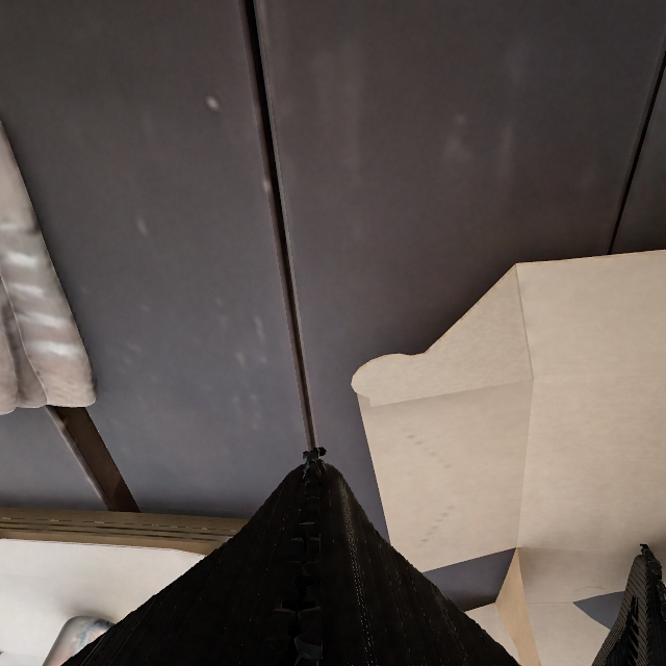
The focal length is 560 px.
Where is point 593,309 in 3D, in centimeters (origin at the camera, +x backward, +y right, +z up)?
(-13.4, 6.3, 0.6)

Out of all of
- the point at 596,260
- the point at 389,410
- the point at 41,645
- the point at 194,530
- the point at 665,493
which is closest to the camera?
the point at 596,260

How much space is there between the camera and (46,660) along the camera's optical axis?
1.007ft

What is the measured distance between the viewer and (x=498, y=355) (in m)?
0.148

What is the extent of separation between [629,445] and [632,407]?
0.020 metres

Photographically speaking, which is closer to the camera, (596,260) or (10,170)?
(596,260)

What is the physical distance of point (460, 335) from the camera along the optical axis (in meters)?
0.138

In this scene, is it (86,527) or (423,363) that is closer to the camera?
(423,363)

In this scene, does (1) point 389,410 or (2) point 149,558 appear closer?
(1) point 389,410

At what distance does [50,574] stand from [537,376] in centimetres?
26.8

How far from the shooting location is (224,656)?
4.2 cm

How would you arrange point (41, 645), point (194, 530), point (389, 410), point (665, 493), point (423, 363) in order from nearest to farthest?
1. point (423, 363)
2. point (389, 410)
3. point (665, 493)
4. point (194, 530)
5. point (41, 645)

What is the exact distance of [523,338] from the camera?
145 mm

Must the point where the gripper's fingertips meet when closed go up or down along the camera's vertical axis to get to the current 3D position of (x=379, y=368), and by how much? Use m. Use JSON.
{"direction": "up", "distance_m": 0.019}

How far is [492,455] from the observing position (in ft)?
0.613

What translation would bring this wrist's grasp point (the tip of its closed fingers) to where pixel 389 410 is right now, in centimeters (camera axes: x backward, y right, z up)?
(-6.2, 2.0, 0.6)

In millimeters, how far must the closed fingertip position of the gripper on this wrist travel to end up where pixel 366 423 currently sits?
66

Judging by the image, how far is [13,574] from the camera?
29.9 cm

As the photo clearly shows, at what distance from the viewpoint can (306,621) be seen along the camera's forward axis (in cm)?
4.6

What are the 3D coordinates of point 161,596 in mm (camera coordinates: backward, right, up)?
(-51, -15, -24)

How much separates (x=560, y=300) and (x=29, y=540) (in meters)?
0.258

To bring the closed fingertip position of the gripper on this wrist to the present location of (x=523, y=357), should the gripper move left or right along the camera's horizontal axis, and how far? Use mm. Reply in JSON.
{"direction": "right", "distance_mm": 55}

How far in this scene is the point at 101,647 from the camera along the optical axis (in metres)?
0.043

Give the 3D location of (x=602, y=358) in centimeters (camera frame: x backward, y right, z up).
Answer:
(-15.0, 7.2, -0.7)

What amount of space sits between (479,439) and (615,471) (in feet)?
0.164

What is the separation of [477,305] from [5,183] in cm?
12.7
